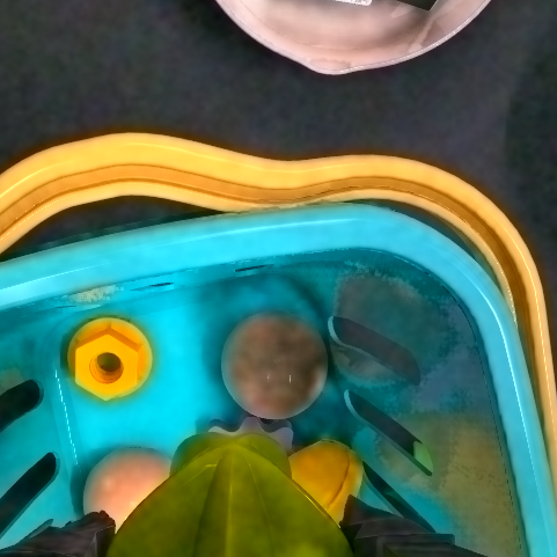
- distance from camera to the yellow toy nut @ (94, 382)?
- About 278 millimetres.
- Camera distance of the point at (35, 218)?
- Depth: 161 millimetres.
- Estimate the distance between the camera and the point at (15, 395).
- I'd say 293 millimetres.
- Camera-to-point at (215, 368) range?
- Roughly 296 millimetres.
